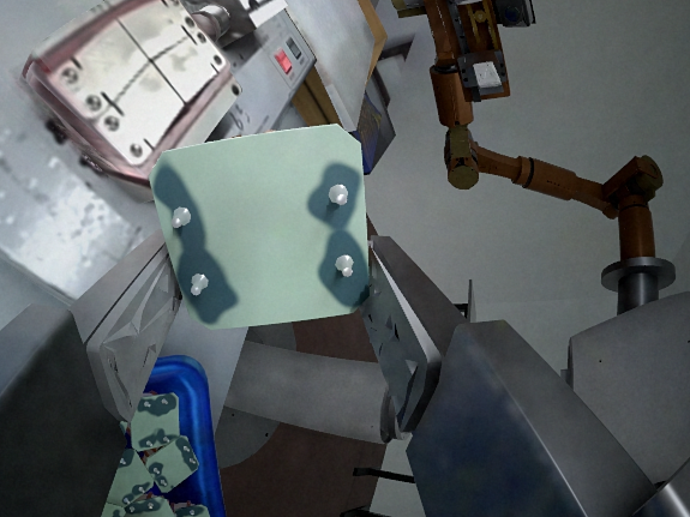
three-part gripper move to the toroid coil near [167, 472]: 8.2 cm left, 16.8 cm down and 3.6 cm forward
